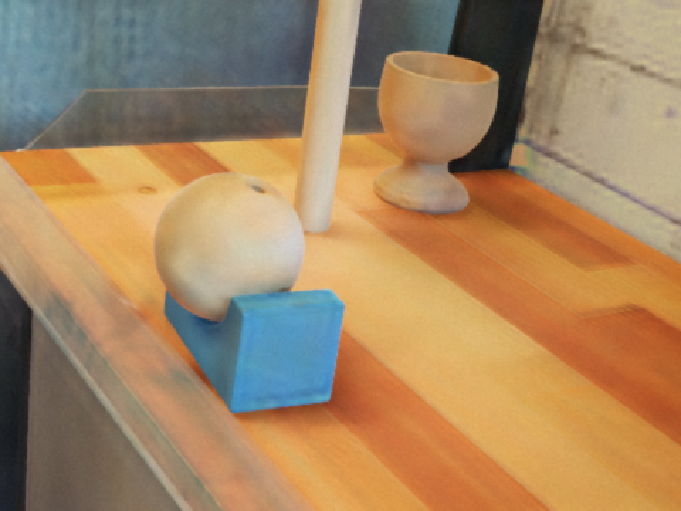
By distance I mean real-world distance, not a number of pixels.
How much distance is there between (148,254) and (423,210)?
12.6cm

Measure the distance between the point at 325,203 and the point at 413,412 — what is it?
0.423 feet

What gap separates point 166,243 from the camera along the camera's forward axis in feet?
1.051

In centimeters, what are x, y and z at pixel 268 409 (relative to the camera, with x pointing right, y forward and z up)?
(-2.0, 32.8, -4.3)

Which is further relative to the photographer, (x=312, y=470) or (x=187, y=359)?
(x=187, y=359)

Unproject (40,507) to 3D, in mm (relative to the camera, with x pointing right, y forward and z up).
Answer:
(-119, 469, -100)

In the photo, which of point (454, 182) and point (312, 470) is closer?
point (312, 470)

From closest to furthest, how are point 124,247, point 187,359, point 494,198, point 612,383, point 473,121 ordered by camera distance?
1. point 187,359
2. point 612,383
3. point 124,247
4. point 473,121
5. point 494,198

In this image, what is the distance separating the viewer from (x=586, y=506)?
30.6 cm

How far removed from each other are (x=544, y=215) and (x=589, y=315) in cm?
9.8

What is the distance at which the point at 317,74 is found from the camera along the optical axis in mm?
427

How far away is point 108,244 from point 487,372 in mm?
142

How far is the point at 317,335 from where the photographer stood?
322 mm

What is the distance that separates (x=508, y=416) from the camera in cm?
34.3

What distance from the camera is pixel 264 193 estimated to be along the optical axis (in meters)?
0.326

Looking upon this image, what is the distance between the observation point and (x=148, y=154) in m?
0.507

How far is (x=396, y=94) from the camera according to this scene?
469mm
